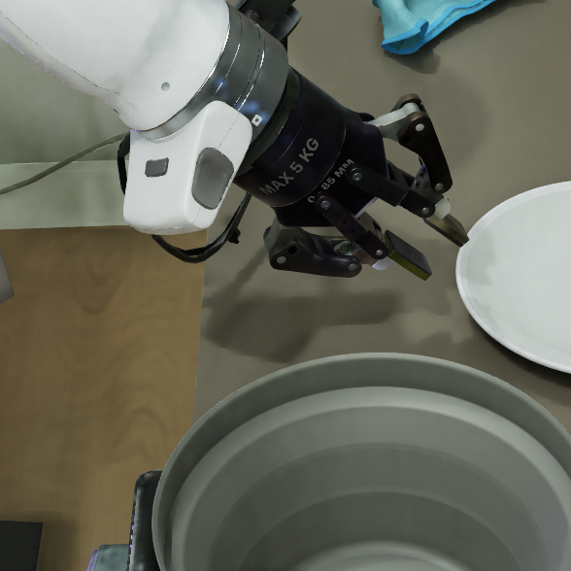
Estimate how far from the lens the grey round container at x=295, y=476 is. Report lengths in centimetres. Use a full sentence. From the viewpoint of this photo, the grey round container at x=295, y=476 is 88.0cm away.
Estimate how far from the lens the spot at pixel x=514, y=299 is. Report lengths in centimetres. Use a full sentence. From the viewpoint of this photo, the spot at pixel x=514, y=299 is 107.2cm away.
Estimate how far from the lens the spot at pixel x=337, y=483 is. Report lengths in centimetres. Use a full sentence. From the viewpoint of this photo, the spot at pixel x=337, y=483 is 89.0cm away.
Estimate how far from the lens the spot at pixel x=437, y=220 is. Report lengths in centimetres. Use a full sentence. From the viewpoint of this photo, the spot at pixel x=437, y=220 is 99.6cm away.
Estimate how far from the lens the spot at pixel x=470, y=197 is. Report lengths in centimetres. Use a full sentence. From the viewpoint of this photo, the spot at pixel x=470, y=197 is 117.4cm away.
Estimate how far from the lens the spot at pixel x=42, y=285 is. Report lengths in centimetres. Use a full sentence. From the viewpoint of this photo, the spot at pixel x=42, y=285 is 256.4cm away.
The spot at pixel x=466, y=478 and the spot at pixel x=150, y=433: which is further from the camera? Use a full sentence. Between the spot at pixel x=466, y=478 and the spot at pixel x=150, y=433, the greater distance from the camera belongs to the spot at pixel x=150, y=433.
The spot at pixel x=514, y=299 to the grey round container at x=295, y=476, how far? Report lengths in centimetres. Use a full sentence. The segment joining the spot at pixel x=514, y=299 and the grey round container at x=295, y=476 has a length of 25.9cm.
